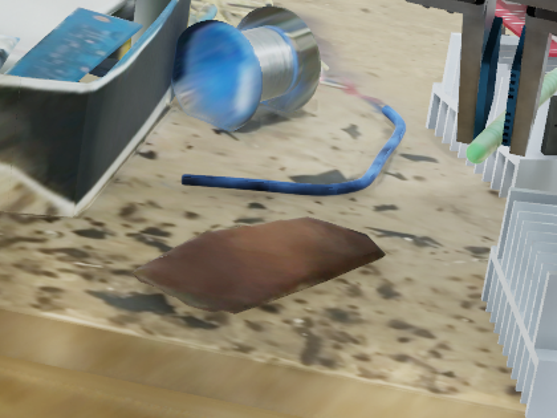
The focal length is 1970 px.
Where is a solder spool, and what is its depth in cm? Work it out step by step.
Position in the image: (218, 73)
Edge pixels: (172, 87), (319, 50)
Apparent span = sqrt((319 - 172)**2 + (87 - 50)**2) = 152 px
Actual span ~ 7.1 cm
Depth = focal length * actual span / apparent span = 1970 * 7.1 / 152 = 92.0 cm
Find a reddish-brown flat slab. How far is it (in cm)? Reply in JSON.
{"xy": [285, 255], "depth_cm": 76.7}
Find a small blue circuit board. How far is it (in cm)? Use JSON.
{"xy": [77, 53], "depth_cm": 85.2}
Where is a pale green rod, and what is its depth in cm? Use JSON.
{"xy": [482, 153], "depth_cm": 68.4}
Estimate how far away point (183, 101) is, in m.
0.917
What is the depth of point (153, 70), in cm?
85.8
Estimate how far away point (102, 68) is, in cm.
95.4
